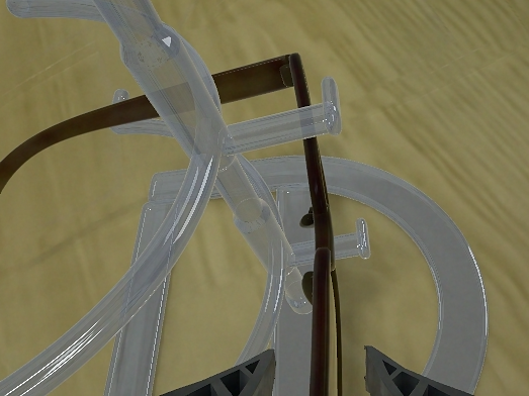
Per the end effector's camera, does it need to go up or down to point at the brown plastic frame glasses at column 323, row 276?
up
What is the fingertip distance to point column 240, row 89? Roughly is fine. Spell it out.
eleven centimetres
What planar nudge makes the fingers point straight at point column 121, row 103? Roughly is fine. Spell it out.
left: seven centimetres, then up: seven centimetres
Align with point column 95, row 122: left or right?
left
